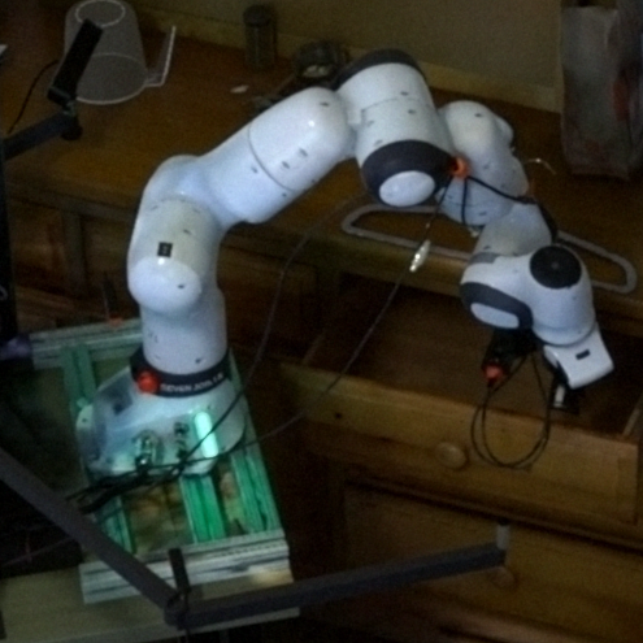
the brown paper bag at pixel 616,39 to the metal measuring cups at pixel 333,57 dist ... 0.54 m.
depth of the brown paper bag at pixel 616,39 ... 4.40 m.
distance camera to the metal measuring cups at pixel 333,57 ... 4.76 m.
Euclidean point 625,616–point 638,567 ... 0.11 m.
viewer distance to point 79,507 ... 4.18 m.
